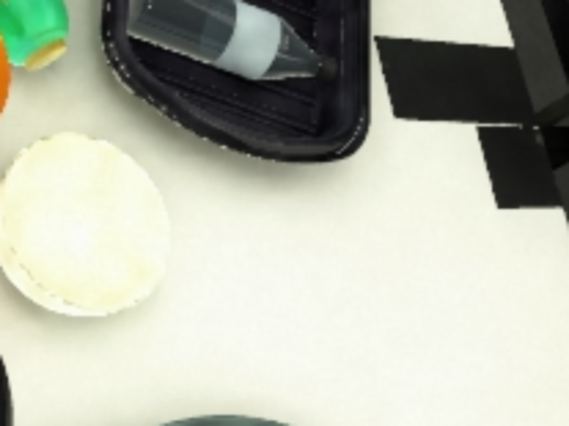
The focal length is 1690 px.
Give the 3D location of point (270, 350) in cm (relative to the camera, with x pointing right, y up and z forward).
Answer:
(-0.7, -6.5, 80.3)

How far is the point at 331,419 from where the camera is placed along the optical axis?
80.8cm

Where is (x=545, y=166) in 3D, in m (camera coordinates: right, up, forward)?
(0.147, 0.026, 0.961)

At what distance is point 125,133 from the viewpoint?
0.801m

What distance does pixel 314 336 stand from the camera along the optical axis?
32.33 inches

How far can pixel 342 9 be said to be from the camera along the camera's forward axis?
88.4 cm

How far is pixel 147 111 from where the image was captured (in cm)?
81.4

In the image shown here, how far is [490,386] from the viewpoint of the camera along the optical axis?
2.871ft

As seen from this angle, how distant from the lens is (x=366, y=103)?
85.8 cm

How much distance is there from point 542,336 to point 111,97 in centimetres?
27.3

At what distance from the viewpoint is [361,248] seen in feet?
2.820
